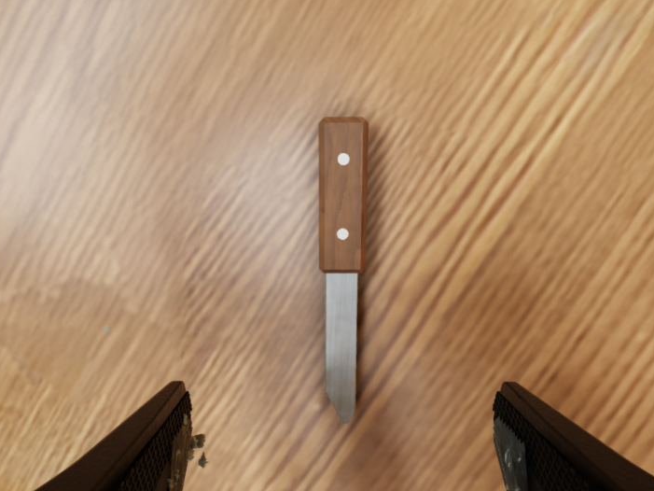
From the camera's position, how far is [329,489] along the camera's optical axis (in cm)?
18.0

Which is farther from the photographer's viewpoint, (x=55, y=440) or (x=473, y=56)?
(x=55, y=440)

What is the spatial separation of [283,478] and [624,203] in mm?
173

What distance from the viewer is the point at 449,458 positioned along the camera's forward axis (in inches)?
7.02

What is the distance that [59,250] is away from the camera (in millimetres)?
163

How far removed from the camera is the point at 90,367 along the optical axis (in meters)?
0.170

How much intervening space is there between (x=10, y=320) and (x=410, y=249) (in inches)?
6.28

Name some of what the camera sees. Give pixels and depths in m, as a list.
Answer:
- knife (342, 180): 0.146 m

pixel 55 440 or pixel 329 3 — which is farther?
pixel 55 440

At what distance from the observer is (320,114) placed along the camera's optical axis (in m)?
0.156

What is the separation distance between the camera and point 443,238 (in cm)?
16.4

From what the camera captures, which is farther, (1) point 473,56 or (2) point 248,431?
(2) point 248,431

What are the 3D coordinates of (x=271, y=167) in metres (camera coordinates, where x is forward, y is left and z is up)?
(0.159, 0.021, 0.029)

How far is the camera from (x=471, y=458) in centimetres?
17.8

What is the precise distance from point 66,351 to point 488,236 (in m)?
0.172

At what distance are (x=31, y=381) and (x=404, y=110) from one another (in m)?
0.181

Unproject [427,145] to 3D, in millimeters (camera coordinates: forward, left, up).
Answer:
(158, -37, 37)

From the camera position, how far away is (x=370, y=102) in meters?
0.155
